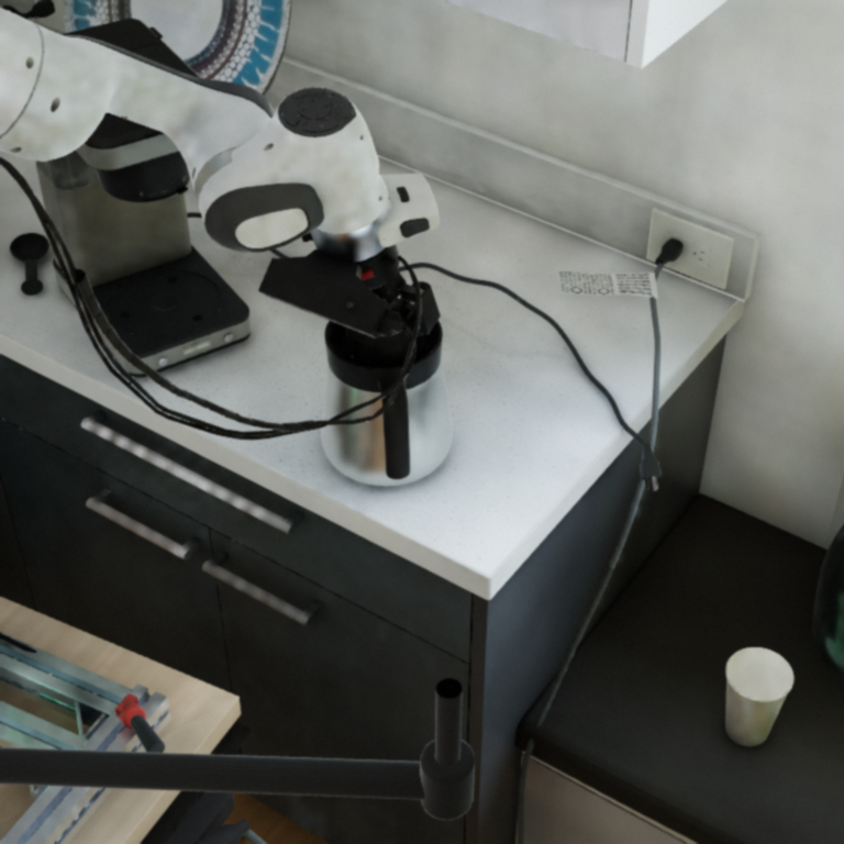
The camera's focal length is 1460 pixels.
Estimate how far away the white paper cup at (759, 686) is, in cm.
200.2
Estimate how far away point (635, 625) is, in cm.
209.1
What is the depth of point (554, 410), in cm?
184.0
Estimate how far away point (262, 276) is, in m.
2.013
